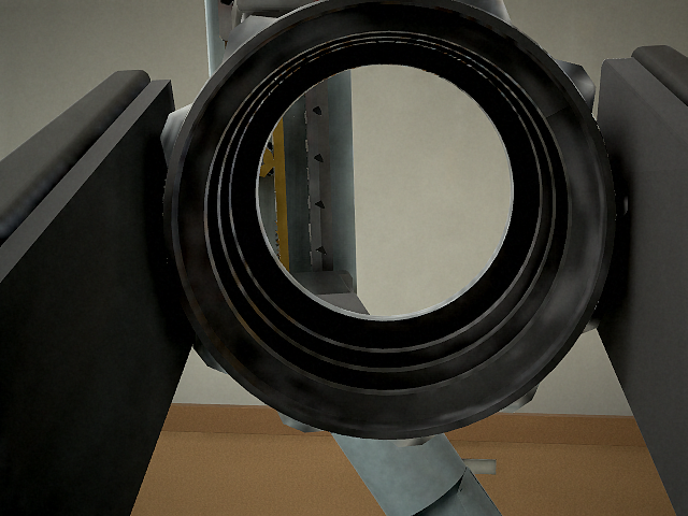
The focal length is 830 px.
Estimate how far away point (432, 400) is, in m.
0.082
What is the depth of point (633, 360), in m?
0.077
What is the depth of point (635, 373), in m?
0.076
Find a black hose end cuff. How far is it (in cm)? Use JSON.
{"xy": [553, 251], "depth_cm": 8.6}
